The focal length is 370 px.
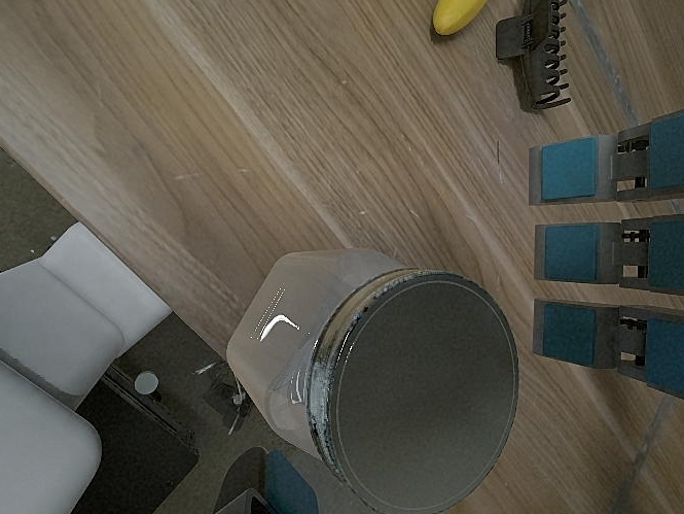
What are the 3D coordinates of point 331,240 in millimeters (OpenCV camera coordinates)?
(-8, -12, 255)

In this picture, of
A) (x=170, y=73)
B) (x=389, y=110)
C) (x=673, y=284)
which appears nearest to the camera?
(x=673, y=284)

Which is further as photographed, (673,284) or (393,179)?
(393,179)

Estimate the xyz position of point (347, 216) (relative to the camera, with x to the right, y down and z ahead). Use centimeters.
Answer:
(0.3, -2.9, 26.1)

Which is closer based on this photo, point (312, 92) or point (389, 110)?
point (312, 92)

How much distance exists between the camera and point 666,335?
0.410 feet

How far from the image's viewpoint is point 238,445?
107.1 centimetres

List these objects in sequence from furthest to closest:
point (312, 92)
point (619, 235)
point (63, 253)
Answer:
point (63, 253)
point (312, 92)
point (619, 235)

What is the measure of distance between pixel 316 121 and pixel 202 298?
14.0 centimetres

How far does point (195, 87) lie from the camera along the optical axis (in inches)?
8.48

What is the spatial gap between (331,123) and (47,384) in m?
0.428

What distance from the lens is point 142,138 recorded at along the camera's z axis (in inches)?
7.95

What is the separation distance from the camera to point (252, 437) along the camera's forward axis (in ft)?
3.578

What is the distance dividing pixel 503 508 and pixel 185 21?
0.443 meters

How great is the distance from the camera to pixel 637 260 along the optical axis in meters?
0.141

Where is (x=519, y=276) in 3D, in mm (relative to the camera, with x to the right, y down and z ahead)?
(161, 18, 341)

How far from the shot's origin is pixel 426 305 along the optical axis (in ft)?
0.416

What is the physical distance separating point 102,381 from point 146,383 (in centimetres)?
8.0

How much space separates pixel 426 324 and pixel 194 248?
14.8cm

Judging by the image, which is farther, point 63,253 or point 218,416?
point 218,416

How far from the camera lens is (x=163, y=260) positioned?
206 mm

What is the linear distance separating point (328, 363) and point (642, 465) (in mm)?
505

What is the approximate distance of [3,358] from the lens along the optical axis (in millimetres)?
378
